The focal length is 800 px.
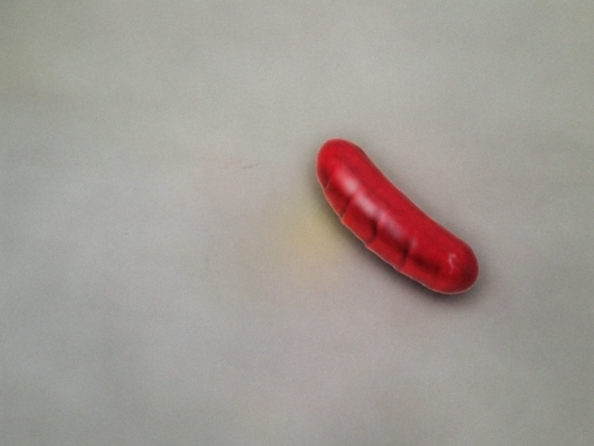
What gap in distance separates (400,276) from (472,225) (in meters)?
0.043

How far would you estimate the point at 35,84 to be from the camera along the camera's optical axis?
0.432m

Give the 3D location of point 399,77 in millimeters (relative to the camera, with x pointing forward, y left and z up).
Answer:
(418, -54, 76)

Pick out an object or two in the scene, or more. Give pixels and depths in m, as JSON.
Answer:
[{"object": "red sausage", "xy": [352, 169], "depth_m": 0.360}]

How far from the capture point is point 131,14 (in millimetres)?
452

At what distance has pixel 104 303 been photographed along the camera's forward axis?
0.367 m

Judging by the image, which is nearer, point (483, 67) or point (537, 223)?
point (537, 223)

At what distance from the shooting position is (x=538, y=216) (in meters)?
0.374

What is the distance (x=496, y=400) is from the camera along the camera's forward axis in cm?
33.5

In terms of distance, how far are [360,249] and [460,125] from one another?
0.086 m

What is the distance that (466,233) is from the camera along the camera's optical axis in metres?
0.373

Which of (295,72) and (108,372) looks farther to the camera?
(295,72)

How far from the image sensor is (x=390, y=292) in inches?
14.21

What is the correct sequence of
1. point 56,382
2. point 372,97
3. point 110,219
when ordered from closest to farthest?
1. point 56,382
2. point 110,219
3. point 372,97

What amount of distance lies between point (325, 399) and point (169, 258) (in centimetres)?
9.9

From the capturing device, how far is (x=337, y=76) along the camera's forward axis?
0.421 metres

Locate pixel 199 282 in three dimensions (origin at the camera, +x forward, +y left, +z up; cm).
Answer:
(36.9, 4.5, -2.7)

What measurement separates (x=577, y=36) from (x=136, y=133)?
23.7 cm
